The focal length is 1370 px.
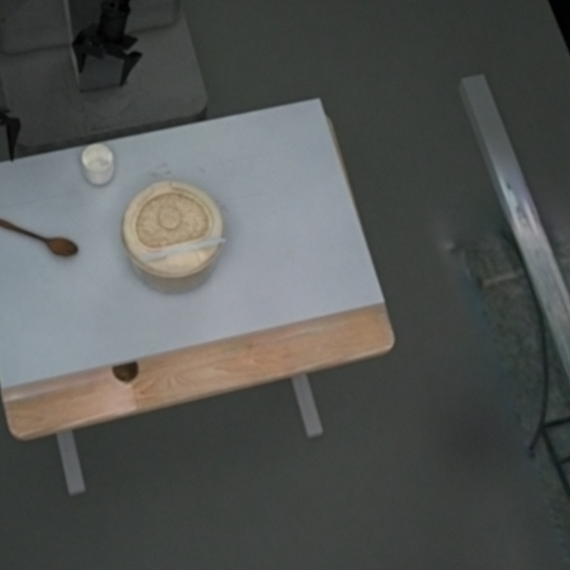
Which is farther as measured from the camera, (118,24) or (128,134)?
(128,134)

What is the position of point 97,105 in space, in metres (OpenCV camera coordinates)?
(-0.474, -0.452, 3.480)

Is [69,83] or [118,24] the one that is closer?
[118,24]

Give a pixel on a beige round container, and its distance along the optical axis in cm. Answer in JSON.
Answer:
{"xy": [185, 274], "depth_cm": 270.5}

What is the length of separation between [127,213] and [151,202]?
6.0 cm

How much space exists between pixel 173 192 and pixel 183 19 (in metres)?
0.982

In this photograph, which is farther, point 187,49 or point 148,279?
point 187,49

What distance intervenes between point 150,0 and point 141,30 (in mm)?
119

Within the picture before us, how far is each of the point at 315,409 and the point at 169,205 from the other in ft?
2.883

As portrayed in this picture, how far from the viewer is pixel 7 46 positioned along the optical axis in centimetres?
349.5

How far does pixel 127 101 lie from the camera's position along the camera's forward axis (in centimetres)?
349.0

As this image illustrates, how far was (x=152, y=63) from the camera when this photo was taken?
3.540m

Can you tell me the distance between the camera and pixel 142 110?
3486 mm

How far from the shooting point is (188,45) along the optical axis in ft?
11.715

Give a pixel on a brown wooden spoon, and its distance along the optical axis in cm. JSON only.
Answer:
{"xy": [68, 246], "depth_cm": 285.2}

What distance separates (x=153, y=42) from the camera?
11.698 ft

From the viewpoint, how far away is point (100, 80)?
3.466 meters

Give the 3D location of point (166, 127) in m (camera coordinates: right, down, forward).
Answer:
(-0.303, -0.401, 3.510)

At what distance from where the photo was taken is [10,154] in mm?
2608

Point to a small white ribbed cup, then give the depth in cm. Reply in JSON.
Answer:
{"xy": [97, 171], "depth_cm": 285.8}
